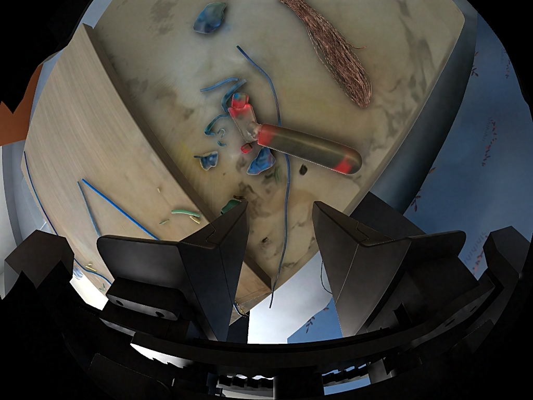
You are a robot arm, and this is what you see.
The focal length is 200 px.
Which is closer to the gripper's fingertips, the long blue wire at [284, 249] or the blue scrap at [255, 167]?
The blue scrap.
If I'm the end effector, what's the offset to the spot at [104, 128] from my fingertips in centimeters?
23.4 centimetres to the left, 5.8 centimetres up, 11.8 centimetres forward.
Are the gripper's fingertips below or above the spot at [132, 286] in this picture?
Above.
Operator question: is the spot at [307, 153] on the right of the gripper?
Yes.
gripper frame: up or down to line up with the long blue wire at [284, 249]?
Down.
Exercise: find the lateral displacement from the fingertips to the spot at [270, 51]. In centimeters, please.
0.4 centimetres to the left.
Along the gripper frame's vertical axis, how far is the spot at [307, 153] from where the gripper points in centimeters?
0.8 centimetres up.
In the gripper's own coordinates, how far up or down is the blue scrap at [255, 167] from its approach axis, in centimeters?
1.4 centimetres down.
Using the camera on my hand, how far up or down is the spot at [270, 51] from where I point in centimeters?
13.3 centimetres up.
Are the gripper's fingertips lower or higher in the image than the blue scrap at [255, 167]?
Lower.
